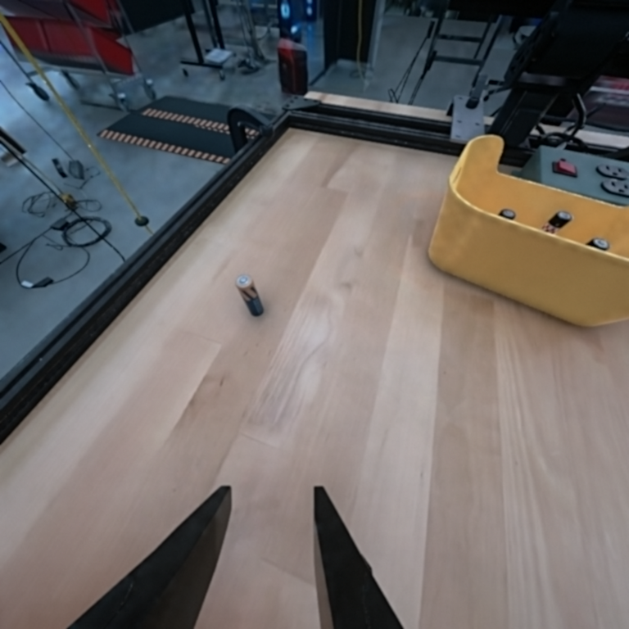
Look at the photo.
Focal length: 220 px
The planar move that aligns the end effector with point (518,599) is 5.3 inches right and 3.6 inches down.
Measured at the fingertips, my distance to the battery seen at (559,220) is 12.9 inches.
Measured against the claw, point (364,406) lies right.
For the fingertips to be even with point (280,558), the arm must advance 1.6 inches.
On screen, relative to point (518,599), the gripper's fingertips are higher.
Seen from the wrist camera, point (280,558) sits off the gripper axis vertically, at 3.1 inches down.
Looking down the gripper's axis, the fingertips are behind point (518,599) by 1.3 inches.
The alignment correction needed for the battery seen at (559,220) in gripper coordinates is 10.0 inches right and 6.2 inches up.
